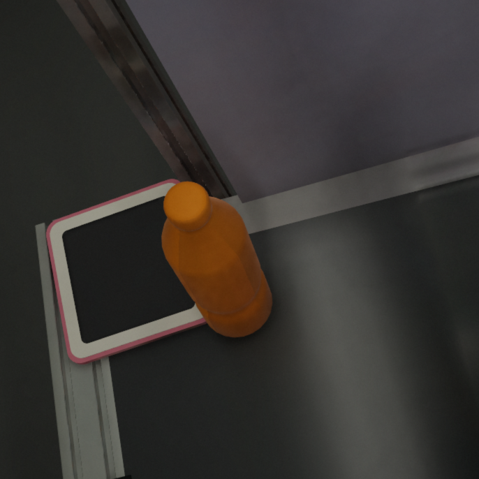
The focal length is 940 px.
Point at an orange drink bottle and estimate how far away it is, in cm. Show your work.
Position in the image: (232, 261)
Opposite edges: (175, 273), (251, 244)
Span in pixels = sqrt((251 - 175)^2 + (273 - 244)^2) = 81 px
True span ≈ 6.2 cm
Distance = focal length * true span / span in pixels = 940 * 6.2 / 81 = 72.0 cm
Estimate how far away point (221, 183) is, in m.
0.91
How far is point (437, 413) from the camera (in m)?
0.76
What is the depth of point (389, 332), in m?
0.80
